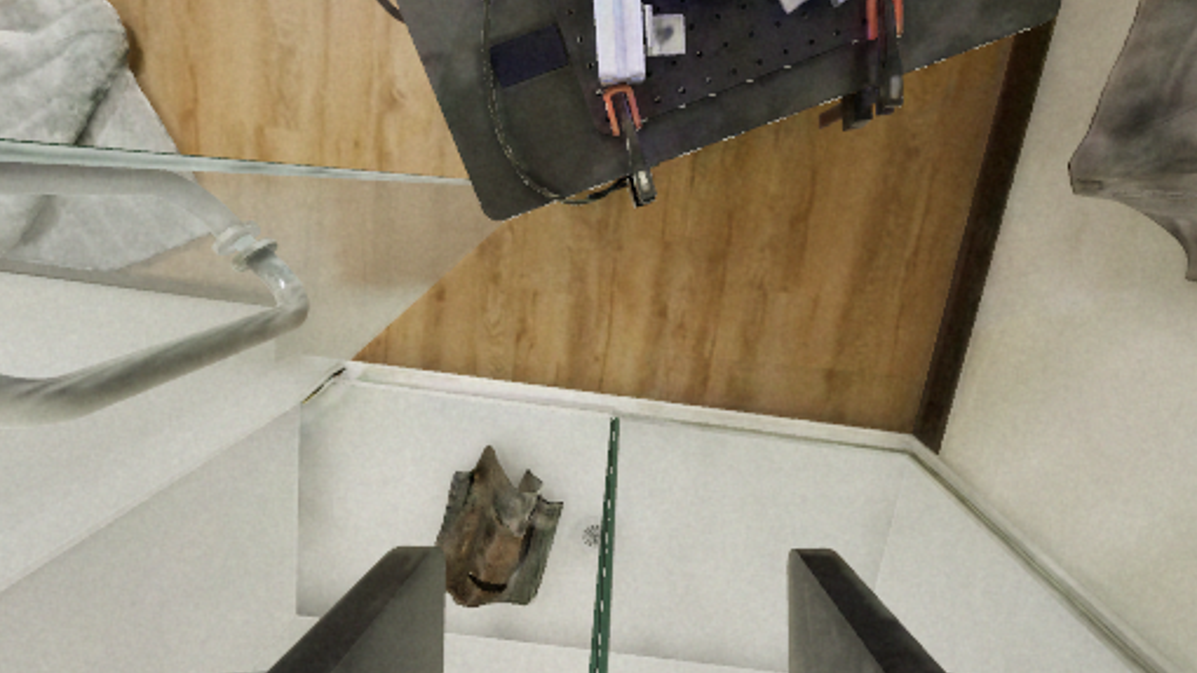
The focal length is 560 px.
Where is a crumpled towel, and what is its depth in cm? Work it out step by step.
Position in the image: (503, 531)
Opposite edges: (443, 517), (551, 546)
Span in pixels = sqrt((551 - 443)^2 + (546 - 517)^2) = 112 px
Actual span ≈ 27.7 cm
Depth = focal length * actual span / span in pixels = 560 * 27.7 / 112 = 138.5 cm
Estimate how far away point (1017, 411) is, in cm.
107.2
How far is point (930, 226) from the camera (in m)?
1.305
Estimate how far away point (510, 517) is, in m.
1.317
